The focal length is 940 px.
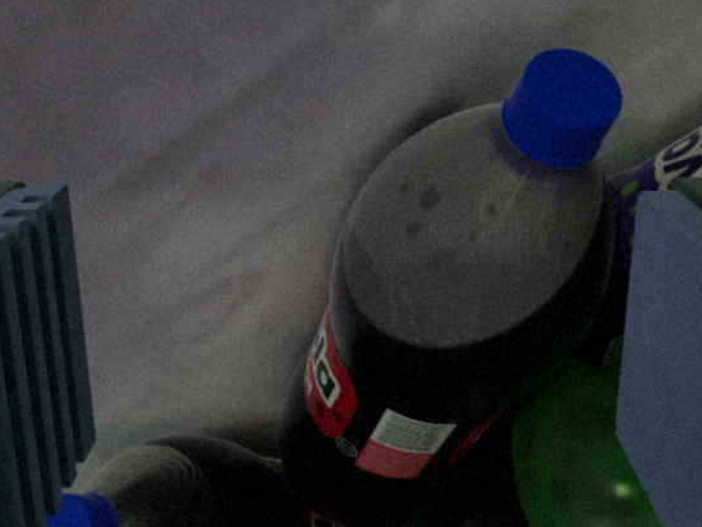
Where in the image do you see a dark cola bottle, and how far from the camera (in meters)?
[505,245], 0.287 meters

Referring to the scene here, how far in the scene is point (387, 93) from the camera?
31.5 cm

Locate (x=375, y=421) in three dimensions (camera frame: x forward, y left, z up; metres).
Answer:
(0.386, -0.010, -0.065)

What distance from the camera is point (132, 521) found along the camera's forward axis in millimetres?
405

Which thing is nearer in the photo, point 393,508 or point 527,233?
point 527,233

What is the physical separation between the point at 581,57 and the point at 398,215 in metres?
0.075

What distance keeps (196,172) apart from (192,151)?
0.012 metres

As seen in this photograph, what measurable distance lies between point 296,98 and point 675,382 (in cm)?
24.0

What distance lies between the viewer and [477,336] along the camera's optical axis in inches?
12.04

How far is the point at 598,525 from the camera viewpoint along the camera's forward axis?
1.079 ft

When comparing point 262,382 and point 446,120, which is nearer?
point 446,120

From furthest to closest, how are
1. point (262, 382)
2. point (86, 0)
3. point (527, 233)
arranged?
1. point (262, 382)
2. point (527, 233)
3. point (86, 0)

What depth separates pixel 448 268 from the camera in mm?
296

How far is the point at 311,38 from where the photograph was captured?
10.76 inches

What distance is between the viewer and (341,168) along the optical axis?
345 millimetres

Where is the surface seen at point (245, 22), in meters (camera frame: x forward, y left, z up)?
(0.256, 0.029, 0.065)

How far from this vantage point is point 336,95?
0.304m

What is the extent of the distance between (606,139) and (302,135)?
0.547 ft
